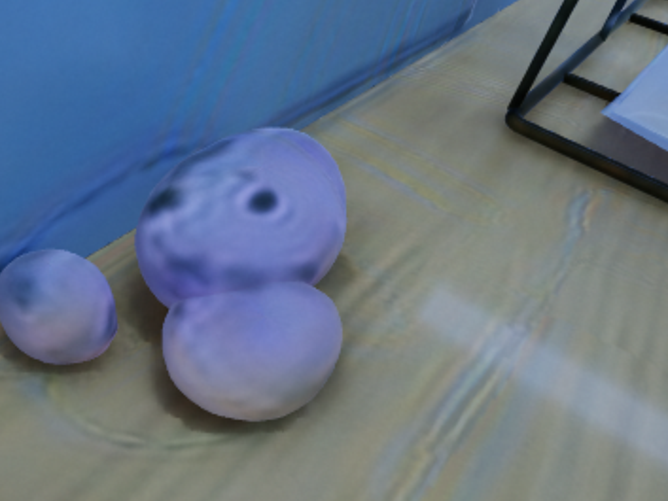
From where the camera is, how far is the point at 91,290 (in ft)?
0.391

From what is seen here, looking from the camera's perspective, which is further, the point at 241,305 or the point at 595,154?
the point at 595,154

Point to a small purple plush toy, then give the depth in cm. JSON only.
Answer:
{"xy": [218, 212], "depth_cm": 12.9}

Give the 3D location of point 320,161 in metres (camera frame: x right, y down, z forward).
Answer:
(-0.004, -0.024, 0.157)

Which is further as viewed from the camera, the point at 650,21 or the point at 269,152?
the point at 650,21

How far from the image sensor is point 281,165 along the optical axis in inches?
5.72

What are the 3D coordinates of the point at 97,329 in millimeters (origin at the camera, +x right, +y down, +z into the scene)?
(-50, 17, 120)

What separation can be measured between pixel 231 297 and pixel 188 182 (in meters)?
0.030

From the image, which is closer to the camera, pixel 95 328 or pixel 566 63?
pixel 95 328

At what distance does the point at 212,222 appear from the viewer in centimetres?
12.7

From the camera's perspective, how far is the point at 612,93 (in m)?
0.262

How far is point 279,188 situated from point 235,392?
50mm

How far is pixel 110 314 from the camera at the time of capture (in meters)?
0.124

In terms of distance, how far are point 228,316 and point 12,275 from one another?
4.5 centimetres

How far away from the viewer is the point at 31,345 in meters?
0.119

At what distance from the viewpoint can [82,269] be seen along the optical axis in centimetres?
12.1

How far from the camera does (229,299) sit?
0.123m

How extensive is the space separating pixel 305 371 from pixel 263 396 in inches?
0.39
